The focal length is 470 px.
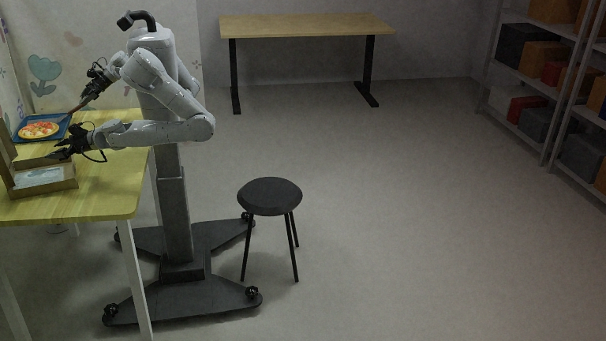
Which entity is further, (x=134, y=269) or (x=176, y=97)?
(x=134, y=269)

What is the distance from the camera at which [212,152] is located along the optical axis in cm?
362.9

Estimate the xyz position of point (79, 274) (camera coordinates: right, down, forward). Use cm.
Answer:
(-116.3, 54.0, 245.0)

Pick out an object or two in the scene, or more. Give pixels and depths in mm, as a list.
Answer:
- blue tray (16, 138): 2133 mm
- stool (257, 196): 2273 mm
- brown cardboard pizza box (70, 181): 1775 mm

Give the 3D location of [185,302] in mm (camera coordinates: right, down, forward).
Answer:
(-551, 621, 2214)

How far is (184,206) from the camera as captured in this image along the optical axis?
2.17m

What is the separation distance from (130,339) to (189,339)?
26.3 cm

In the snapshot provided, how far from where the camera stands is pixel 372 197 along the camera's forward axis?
3129 mm

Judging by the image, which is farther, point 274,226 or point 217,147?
point 217,147

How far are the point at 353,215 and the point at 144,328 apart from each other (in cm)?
142.0

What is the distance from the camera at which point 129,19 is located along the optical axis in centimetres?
173.9

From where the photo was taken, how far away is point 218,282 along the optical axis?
2.34 metres

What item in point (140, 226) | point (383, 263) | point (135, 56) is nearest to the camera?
point (135, 56)

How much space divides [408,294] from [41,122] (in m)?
1.96

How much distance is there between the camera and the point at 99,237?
271.6cm

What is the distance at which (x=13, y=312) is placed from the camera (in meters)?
1.87

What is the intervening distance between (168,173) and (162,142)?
35.9 centimetres

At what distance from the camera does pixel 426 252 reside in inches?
104.62
